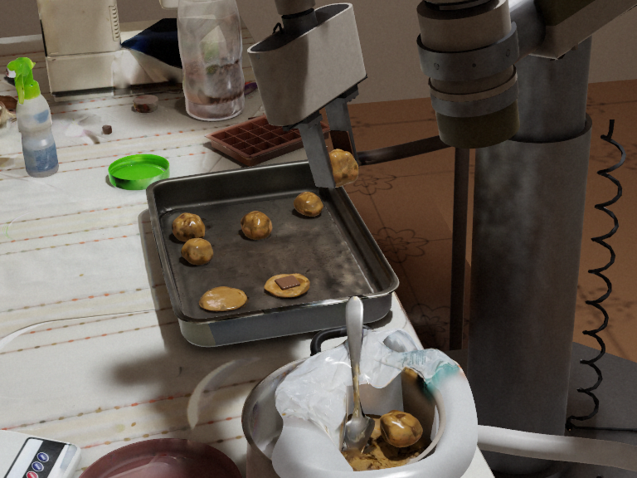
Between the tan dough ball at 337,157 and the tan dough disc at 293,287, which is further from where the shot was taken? My answer is the tan dough disc.
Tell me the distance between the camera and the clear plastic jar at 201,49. 6.7 ft from the camera.
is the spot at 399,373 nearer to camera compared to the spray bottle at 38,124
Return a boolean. True
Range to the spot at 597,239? The camera is 5.5 ft from the spot at 597,239.
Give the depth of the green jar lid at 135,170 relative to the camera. Roughly 6.4 ft.
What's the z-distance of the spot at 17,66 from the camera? 5.9 ft or so.
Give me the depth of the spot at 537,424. Approximately 5.7 ft.
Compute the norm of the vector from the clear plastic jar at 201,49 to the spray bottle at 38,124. About 1.1 ft, straight-line.
